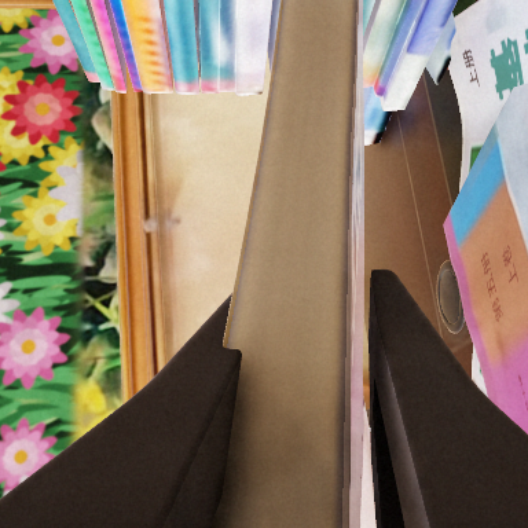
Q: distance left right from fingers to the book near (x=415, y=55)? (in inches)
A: right by 1.6 in
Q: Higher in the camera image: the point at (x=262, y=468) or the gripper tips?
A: the gripper tips
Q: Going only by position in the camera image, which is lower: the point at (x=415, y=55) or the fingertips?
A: the fingertips
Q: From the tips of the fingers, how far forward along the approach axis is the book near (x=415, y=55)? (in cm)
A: 25.6 cm
